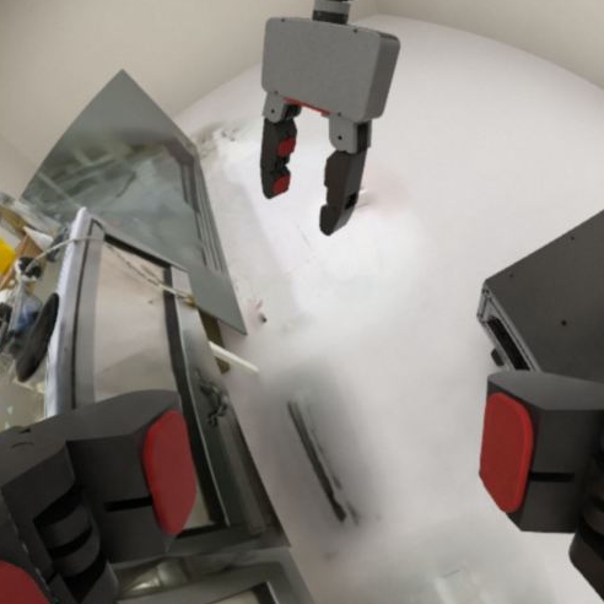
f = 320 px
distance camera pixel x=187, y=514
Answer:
7.8 centimeters
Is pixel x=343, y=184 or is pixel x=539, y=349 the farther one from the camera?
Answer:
Pixel x=539, y=349
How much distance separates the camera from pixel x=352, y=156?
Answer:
36.3 centimeters
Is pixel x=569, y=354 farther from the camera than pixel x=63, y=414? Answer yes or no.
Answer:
Yes
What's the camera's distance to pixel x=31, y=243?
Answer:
46.5 centimeters
